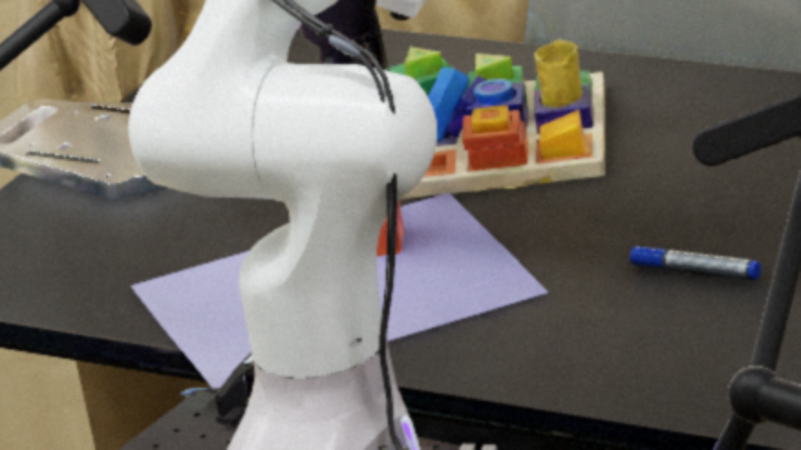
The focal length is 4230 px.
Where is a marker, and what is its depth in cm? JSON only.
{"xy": [683, 258], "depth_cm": 386.6}
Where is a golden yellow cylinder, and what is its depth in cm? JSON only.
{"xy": [566, 79], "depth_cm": 415.4}
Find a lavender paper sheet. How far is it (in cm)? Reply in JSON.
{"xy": [437, 291], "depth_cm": 392.3}
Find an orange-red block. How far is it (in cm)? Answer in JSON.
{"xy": [480, 161], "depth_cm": 411.4}
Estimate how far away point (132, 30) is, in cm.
362.4
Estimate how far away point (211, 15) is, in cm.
335.3
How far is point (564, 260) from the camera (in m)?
3.942
